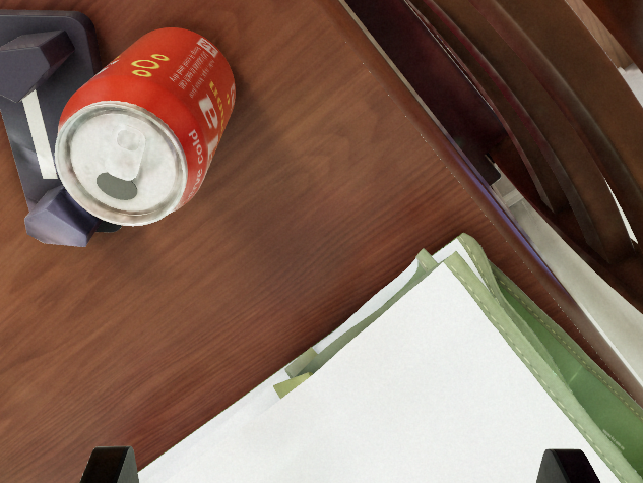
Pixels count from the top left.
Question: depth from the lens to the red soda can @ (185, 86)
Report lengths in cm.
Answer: That's 25.7 cm.

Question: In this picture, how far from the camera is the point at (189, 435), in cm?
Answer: About 50.8 cm from the camera.

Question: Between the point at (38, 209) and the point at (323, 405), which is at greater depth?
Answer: My answer is the point at (323, 405).

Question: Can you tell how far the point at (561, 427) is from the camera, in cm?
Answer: The depth is 32.6 cm.

